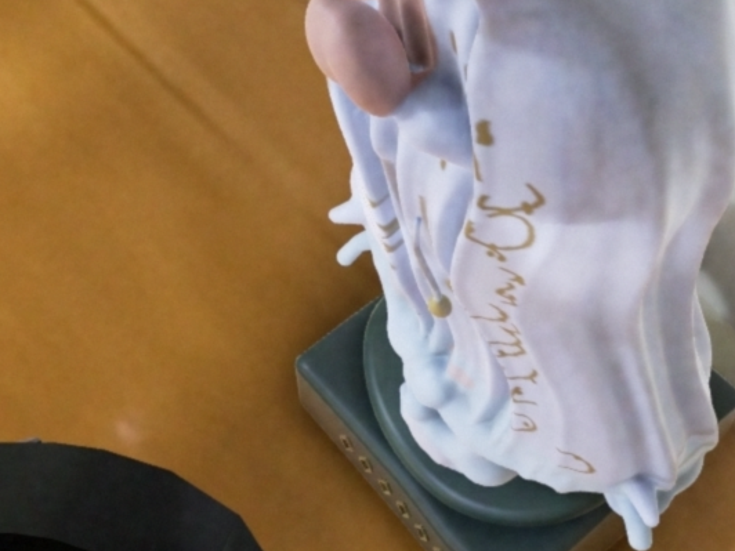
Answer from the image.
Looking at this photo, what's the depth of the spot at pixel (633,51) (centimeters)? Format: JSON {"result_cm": 13.0}
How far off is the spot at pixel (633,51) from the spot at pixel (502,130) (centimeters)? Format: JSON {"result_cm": 1.9}
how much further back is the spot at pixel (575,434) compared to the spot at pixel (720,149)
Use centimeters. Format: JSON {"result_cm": 9.6}
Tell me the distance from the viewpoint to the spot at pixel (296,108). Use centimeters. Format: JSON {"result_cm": 40.3}
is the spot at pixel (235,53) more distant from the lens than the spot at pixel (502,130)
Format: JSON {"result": true}
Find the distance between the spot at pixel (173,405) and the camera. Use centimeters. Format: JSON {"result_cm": 37.7}
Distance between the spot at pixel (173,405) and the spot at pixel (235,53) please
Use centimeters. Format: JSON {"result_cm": 10.6}
